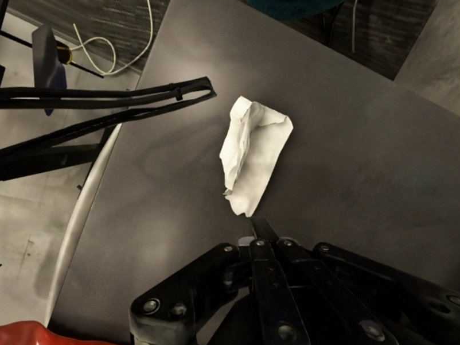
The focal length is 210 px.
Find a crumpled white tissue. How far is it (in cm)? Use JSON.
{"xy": [245, 170], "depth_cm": 23.3}
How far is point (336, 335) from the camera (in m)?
0.066
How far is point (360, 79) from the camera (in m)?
0.229
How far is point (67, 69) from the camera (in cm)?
102.9
